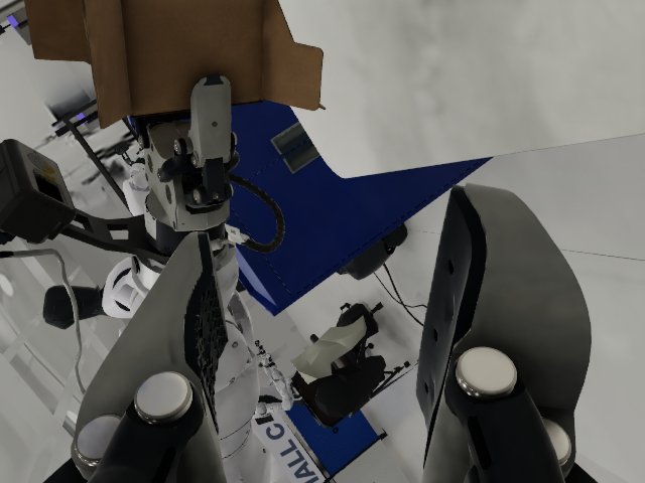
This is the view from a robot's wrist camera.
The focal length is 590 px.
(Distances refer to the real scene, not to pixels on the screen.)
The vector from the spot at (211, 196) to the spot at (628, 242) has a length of 1.5 m.
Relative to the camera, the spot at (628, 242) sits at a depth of 1.5 m.
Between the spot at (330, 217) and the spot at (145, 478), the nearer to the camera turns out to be the spot at (145, 478).
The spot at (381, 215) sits 1.6 m from the camera.
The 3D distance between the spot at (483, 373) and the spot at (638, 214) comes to 1.6 m.
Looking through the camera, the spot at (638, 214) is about 1.4 m away.
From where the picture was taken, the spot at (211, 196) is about 0.4 m away.
